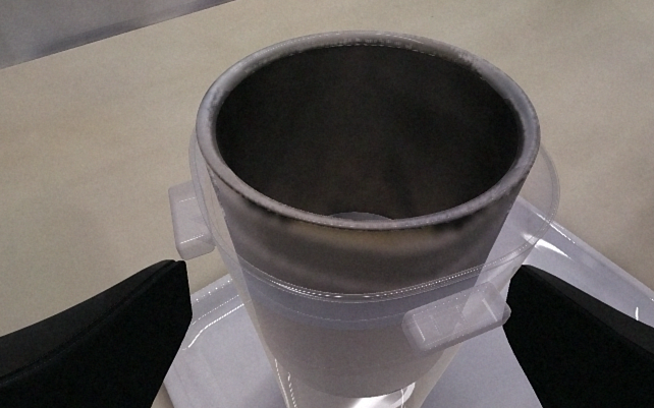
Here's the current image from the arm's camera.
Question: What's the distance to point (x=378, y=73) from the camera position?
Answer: around 11 cm

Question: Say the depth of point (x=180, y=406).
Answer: around 20 cm

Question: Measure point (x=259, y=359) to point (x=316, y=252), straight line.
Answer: around 18 cm

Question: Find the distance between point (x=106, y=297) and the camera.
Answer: around 9 cm

